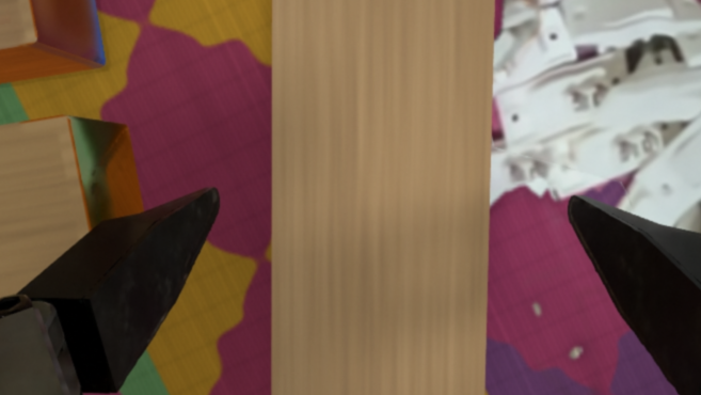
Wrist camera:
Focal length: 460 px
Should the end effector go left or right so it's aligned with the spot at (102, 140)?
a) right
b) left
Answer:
b
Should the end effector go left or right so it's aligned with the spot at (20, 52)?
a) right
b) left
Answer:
b
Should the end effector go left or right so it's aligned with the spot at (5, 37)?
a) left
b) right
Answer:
a
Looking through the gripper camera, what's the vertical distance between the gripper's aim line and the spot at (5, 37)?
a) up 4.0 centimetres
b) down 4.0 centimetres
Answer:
a
